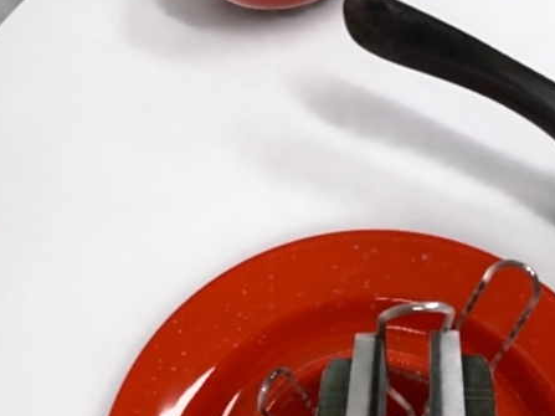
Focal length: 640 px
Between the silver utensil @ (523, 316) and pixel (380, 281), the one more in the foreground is the silver utensil @ (523, 316).
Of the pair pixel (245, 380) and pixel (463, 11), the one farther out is pixel (463, 11).
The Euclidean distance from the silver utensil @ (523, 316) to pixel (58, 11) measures 47.3 cm.
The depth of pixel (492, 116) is 37.8 cm.
